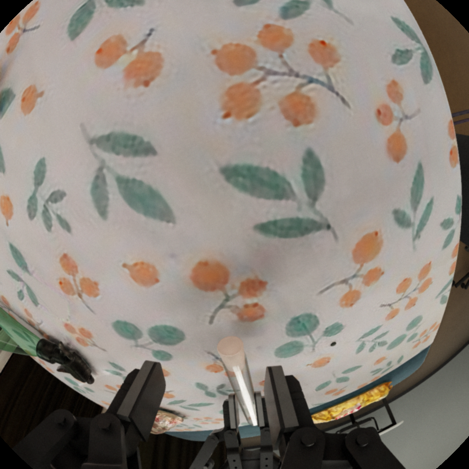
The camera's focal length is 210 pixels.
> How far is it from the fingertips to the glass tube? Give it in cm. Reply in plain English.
8.5 centimetres from the fingertips.
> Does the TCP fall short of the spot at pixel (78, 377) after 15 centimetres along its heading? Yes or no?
No.
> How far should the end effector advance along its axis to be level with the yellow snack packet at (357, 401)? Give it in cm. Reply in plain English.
15.9 centimetres forward.
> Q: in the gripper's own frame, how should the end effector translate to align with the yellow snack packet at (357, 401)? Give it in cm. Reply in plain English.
Translate 26.4 centimetres right and 30.0 centimetres down.
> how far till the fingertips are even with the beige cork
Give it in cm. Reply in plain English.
Approx. 4.4 centimetres.
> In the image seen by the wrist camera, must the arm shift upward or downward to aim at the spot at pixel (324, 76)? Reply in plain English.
Up, in its own frame.
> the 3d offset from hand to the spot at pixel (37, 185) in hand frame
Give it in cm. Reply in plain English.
The fingertips need to go 13.8 centimetres left, 10.4 centimetres up and 4.1 centimetres forward.
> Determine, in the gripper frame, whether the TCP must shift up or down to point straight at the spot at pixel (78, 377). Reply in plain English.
In the tool frame, the vertical direction toward the spot at pixel (78, 377) is down.
